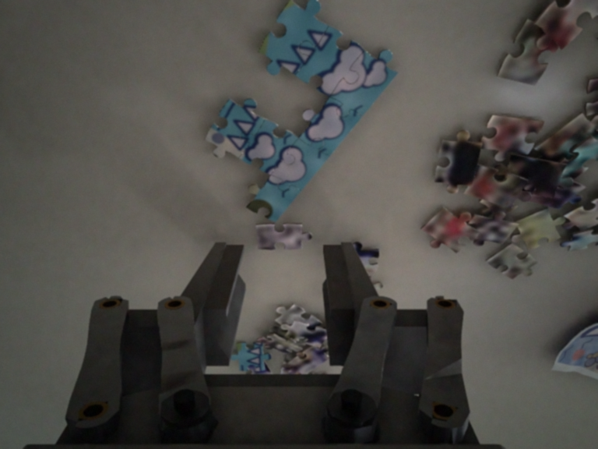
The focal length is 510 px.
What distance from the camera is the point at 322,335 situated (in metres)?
0.260

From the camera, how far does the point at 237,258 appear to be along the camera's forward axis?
198 mm

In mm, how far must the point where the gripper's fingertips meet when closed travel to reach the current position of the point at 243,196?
35

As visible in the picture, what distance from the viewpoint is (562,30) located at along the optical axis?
0.162 metres

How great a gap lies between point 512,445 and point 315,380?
302mm

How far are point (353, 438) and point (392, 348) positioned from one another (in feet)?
0.167

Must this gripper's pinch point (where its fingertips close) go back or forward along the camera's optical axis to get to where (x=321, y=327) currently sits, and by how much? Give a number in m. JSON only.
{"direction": "forward", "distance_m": 0.055}

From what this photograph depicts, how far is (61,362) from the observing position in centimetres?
29.1

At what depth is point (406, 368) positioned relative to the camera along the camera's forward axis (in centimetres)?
15.2

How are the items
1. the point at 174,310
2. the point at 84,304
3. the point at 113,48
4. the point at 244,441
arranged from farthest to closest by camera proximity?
1. the point at 84,304
2. the point at 113,48
3. the point at 174,310
4. the point at 244,441

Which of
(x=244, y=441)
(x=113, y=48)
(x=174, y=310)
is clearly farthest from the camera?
(x=113, y=48)

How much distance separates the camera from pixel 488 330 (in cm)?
27.2

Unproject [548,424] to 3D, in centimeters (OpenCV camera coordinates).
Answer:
(16.7, 13.4, 33.9)

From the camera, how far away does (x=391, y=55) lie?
170mm

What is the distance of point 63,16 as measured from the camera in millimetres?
163

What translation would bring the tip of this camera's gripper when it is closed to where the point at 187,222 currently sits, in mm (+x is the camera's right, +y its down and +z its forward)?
(-42, -19, 7)

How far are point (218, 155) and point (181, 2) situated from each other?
0.056 m

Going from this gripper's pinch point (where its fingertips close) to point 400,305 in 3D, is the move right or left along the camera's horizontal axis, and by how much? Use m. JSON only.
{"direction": "right", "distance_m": 0.058}

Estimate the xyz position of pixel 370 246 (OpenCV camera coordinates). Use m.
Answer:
(0.033, 0.010, 0.231)

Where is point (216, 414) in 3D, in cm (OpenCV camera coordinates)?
(-1.8, 4.2, 11.2)

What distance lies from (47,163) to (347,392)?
15.7 cm

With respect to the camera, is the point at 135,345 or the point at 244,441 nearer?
the point at 244,441

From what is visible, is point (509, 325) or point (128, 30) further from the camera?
point (509, 325)

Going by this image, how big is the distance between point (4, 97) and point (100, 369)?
118 millimetres

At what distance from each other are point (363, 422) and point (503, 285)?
0.563 ft

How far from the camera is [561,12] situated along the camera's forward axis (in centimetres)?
15.8

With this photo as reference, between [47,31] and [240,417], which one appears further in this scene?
[47,31]
